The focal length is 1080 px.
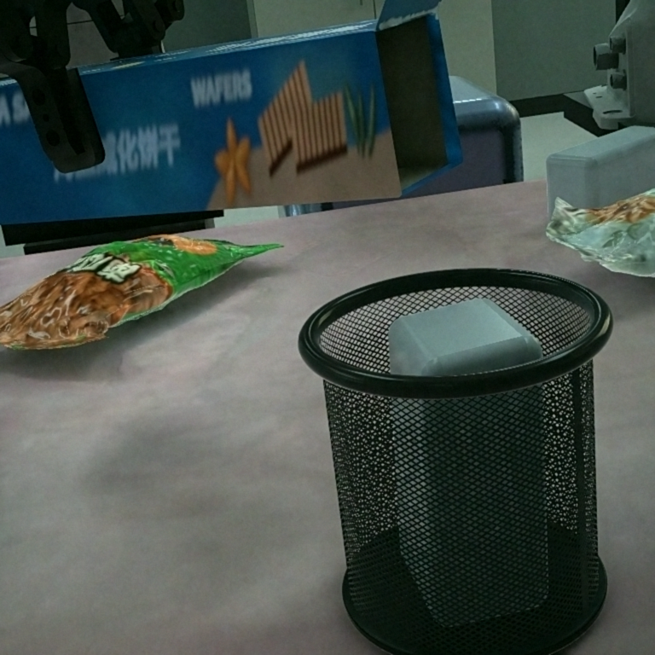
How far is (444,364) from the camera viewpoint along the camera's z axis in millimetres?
299

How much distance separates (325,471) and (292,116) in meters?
0.144

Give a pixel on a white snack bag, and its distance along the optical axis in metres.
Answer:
[609, 229], 0.574 metres

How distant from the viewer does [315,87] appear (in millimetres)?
371

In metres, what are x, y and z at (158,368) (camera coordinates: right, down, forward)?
(-0.088, 0.021, 0.560)

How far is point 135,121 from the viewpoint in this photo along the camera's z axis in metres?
0.411

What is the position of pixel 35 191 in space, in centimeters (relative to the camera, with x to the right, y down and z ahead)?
(-12.1, -5.6, 44.7)

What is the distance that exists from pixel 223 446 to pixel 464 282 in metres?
0.159

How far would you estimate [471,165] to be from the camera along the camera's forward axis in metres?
1.011

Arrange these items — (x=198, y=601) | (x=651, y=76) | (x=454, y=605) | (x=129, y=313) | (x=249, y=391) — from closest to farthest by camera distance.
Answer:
(x=454, y=605), (x=198, y=601), (x=249, y=391), (x=129, y=313), (x=651, y=76)

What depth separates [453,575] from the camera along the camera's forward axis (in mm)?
304

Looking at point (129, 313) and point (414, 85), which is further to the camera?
point (129, 313)

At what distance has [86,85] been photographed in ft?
1.362

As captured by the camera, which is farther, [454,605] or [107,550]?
[107,550]

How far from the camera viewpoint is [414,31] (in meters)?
0.391

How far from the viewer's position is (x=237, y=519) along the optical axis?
40.9cm

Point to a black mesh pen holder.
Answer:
[386,618]

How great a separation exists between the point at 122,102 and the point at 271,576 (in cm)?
18.5

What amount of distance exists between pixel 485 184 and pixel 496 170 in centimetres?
1.6
